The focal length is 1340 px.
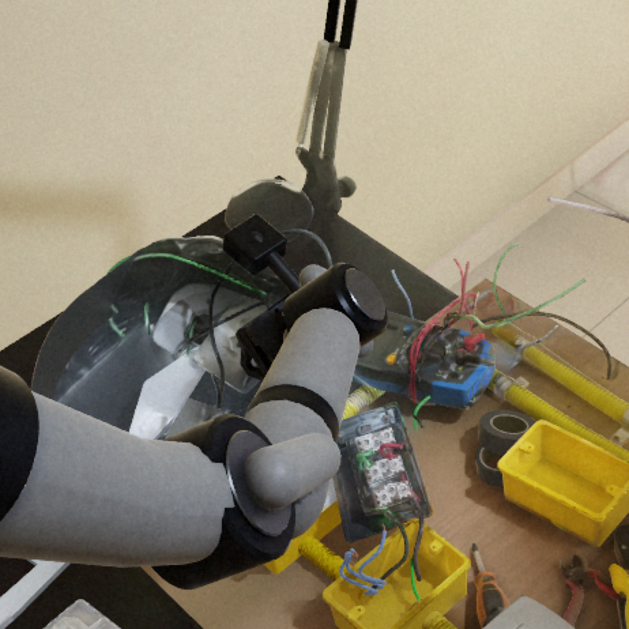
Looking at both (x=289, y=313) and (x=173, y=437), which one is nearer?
(x=173, y=437)

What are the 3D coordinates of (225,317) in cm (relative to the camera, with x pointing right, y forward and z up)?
(-8.5, 129.8, -0.3)

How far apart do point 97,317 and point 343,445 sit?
0.246 meters

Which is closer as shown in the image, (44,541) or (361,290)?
(44,541)

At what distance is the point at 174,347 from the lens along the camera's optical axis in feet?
4.282

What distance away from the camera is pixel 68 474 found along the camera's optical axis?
61.9 cm

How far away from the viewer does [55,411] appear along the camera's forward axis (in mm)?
630

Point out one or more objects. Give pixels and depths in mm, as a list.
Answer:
- empty yellow outlet box (539, 474): 1186 mm
- blue multimeter (448, 376): 1220 mm

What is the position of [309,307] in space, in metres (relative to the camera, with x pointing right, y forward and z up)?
(-0.003, 1.010, 0.006)

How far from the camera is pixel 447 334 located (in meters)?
1.259

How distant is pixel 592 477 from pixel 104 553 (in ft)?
1.995

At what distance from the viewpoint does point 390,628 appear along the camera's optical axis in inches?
41.19

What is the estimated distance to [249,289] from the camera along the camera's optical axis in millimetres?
1251

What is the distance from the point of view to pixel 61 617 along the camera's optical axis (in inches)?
45.91

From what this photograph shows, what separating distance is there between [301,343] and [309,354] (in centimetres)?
1.8

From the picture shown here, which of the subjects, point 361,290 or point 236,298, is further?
point 236,298

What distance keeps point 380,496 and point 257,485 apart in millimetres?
369

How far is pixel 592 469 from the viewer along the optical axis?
1159 millimetres
